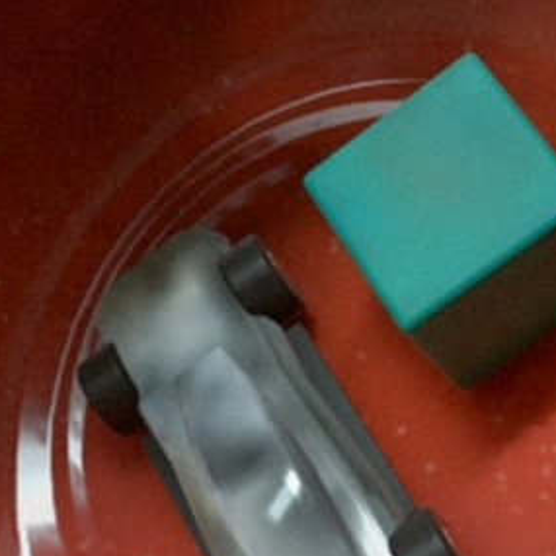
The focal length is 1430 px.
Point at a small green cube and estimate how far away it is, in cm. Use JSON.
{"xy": [455, 221], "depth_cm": 16.1}
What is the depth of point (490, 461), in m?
0.179
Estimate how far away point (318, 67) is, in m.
0.201
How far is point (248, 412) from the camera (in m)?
0.178
